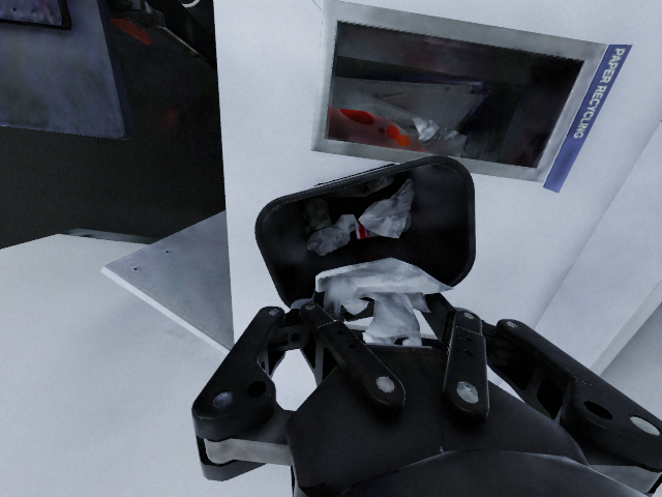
When you look at this photo, can you tell me which of the two, the crumpled paper at x=361, y=281 or the point at x=278, y=455, is positioned farther away from the camera that took it? -> crumpled paper at x=361, y=281
I want to know how far the point at x=390, y=128 is from the camera. In inches, please. Round it. -> 18
I need to know which is nearer the camera, the point at x=562, y=153 or the point at x=129, y=217. -> point at x=562, y=153
Depth of the point at x=333, y=166 from the viewer, in inches? Round it. -> 13
distance from camera to the point at x=114, y=56, in inches? Round it. -> 13
What's the straight distance from the point at x=562, y=153 over to the point at x=129, y=217, in inches? Round it. -> 69
